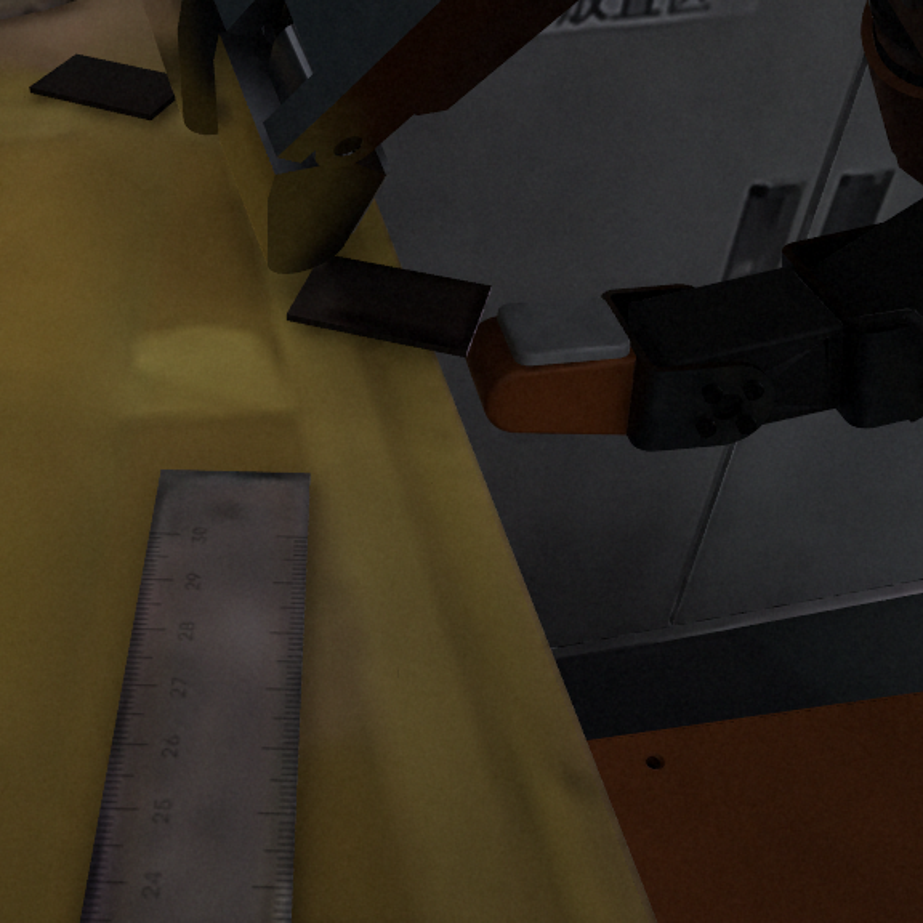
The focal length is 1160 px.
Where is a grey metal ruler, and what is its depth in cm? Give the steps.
Pixel: (242, 574)
Edges: (120, 694), (301, 702)
Apparent span = sqrt((301 - 120)**2 + (702 - 694)**2) = 181 px
Real span ~ 2.6 cm
Depth = focal length * real span / apparent span = 1160 * 2.6 / 181 = 16.7 cm
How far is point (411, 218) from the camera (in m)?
0.76
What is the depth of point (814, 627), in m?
1.18
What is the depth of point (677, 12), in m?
0.69
